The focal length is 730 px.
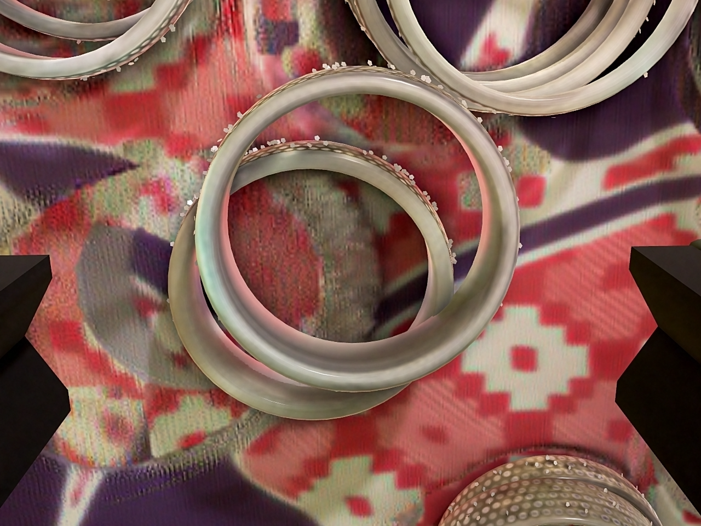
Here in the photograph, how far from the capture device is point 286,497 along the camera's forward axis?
0.202 m

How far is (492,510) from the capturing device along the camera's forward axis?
0.178 meters

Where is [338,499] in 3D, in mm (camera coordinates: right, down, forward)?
(-3, 66, 203)

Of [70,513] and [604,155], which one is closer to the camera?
[604,155]

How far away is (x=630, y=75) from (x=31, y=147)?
135 millimetres

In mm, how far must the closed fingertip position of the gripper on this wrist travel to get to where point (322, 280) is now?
80

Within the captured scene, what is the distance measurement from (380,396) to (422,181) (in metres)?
0.053

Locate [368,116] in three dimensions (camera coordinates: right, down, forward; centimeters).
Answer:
(0.4, -3.4, 17.2)

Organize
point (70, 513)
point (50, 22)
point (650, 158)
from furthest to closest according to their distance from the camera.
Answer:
point (70, 513), point (650, 158), point (50, 22)

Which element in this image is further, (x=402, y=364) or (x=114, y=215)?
(x=114, y=215)

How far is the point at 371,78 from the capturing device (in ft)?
0.442

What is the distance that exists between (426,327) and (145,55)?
8.9 centimetres

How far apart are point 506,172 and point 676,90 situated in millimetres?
60

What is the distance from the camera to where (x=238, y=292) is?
0.508 feet

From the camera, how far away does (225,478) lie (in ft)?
0.652

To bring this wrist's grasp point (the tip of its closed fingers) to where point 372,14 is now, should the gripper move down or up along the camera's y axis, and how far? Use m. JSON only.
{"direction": "up", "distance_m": 0.056}

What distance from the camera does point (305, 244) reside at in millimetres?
181

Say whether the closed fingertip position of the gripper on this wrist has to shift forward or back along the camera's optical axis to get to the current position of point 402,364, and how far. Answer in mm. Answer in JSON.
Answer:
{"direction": "forward", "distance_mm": 49}

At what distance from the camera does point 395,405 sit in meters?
0.195

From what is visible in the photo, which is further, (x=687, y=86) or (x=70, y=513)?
(x=70, y=513)

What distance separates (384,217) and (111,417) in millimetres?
89

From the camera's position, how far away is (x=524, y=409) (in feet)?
0.641

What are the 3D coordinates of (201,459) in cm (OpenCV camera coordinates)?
(-4.0, 5.3, 19.7)

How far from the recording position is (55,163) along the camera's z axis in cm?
17.4

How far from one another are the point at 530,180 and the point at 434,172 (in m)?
0.024

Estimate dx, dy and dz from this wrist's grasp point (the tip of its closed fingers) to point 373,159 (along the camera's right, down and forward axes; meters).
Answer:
(0.006, -0.028, 0.057)

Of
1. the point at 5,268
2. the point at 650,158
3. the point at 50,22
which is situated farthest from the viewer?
the point at 650,158
